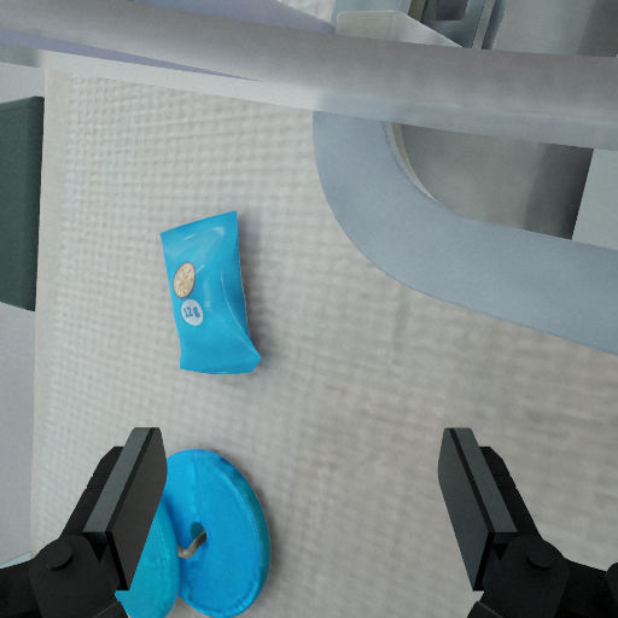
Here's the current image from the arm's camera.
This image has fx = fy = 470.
Question: To line the hand up with the surface at (514, 140), how far left or right, and how far up or down?
1: 7cm right, then 8cm up
2: 7cm right, then 8cm down
3: 7cm left, then 8cm up
4: 7cm left, then 8cm down
Answer: 1

Question: Am I supposed to move up or down in my camera frame to point at the surface at (593, 227)?
1: up
2: down
Answer: 1

Question: Give the lateral move that would center the gripper on the blue snack packet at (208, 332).
1: 6cm right
2: 6cm left
Answer: 2

Question: How far must the jaws travel forward to reach the level of the blue snack packet?
1: 13cm
2: 5cm
3: 8cm
4: 3cm
Answer: 1

Question: How far forward along the approach axis does the surface at (157, 579) sit relative to the gripper's fingertips?
1: 8cm
2: 16cm
3: 4cm
4: 33cm
Answer: 1

Question: For alignment with the surface at (157, 579), would you move the gripper left or right?
1: right
2: left
Answer: 2

Question: How far ahead along the tool axis is the surface at (593, 227) from the TCP?
1: 4cm
2: 6cm
Answer: 2

Question: how far ahead of the gripper tips is the surface at (514, 140) along its axis
1: 4cm
2: 2cm
Answer: 1

